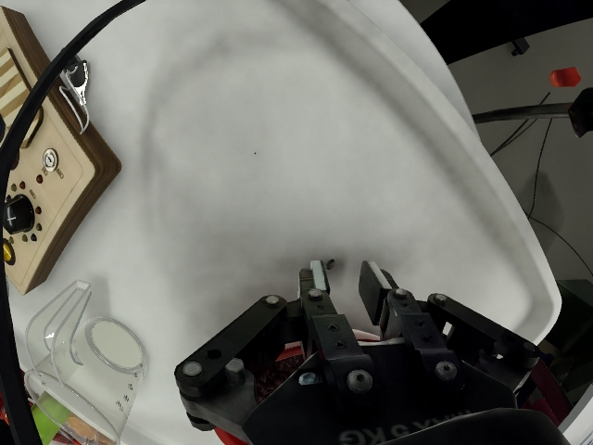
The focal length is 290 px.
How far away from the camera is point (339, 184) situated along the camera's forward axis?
171 mm

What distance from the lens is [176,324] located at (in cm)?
19.7

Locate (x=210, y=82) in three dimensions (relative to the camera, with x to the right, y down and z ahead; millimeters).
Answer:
(-50, -82, 151)

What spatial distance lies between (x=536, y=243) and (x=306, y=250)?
17.1 centimetres

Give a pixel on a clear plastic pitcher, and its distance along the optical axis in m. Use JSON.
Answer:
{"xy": [83, 377], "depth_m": 0.129}

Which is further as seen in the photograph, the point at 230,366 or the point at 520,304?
the point at 520,304

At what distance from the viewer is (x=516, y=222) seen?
15.4 centimetres

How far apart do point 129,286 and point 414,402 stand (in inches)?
7.87

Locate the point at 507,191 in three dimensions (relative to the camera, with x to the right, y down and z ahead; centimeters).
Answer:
(13.3, -2.0, 14.8)

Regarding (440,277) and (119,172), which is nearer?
(119,172)

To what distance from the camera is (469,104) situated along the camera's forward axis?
32.95 inches

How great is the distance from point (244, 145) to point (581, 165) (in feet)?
5.326

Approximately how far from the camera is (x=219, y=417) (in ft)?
0.220

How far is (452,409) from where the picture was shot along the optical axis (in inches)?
2.38

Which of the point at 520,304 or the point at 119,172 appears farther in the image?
the point at 520,304

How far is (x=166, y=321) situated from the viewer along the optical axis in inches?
7.72

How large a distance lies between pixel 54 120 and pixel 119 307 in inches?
5.77

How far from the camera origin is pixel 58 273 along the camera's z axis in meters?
0.184
